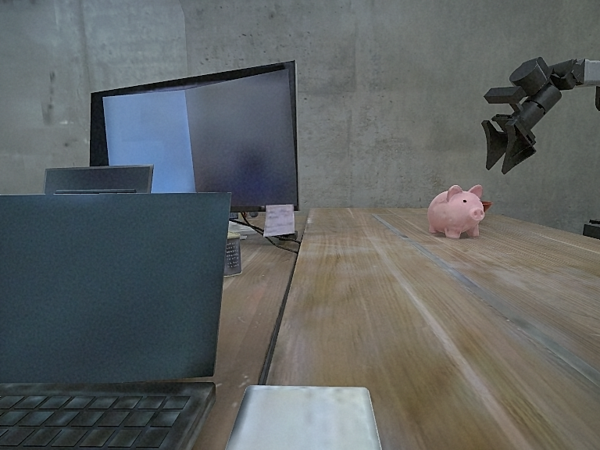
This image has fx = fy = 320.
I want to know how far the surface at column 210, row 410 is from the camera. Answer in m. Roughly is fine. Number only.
0.28
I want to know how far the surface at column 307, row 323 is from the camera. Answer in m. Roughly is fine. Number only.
0.37
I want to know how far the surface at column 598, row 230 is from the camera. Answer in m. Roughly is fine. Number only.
0.97
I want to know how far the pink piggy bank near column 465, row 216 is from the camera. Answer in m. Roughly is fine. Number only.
0.78
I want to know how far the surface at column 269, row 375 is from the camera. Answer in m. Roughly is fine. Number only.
0.27
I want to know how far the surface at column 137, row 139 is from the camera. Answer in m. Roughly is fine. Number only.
0.88
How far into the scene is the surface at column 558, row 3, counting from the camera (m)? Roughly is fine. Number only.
1.31
